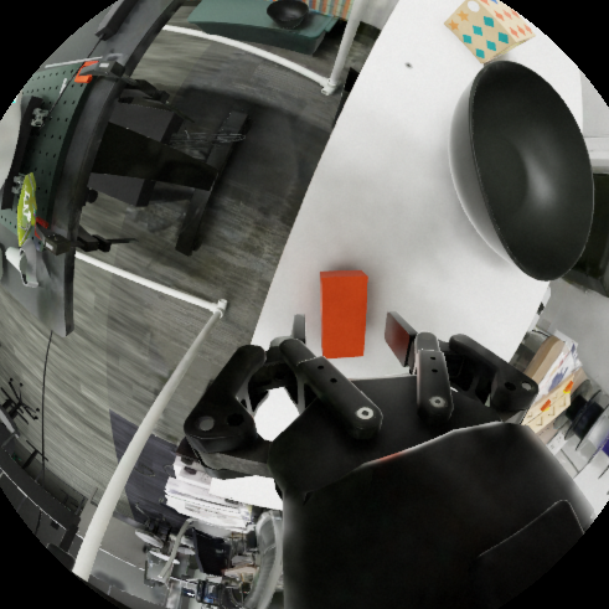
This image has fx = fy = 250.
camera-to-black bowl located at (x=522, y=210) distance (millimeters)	161
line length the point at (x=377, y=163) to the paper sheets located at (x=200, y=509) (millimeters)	1093
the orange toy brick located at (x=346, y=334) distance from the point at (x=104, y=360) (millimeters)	1725
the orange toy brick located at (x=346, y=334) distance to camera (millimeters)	179
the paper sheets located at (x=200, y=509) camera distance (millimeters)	644
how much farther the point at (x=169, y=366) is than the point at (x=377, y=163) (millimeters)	1061
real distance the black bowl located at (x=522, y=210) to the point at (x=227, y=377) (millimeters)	279
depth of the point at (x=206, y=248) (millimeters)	1003
